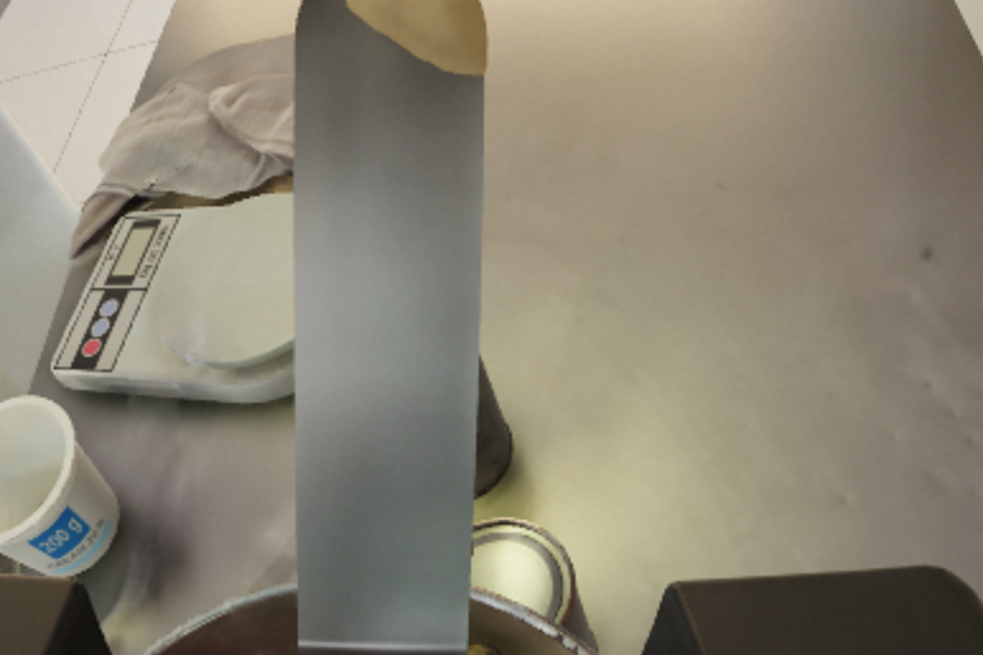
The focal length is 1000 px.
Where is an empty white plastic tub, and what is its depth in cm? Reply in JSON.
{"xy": [75, 500], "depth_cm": 54.7}
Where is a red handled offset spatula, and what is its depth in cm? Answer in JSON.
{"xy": [352, 187], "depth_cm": 14.3}
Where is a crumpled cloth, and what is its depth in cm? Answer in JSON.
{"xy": [225, 121], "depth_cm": 76.8}
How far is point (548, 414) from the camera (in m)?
0.555
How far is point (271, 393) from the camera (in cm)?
61.2
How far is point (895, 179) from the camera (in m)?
0.571
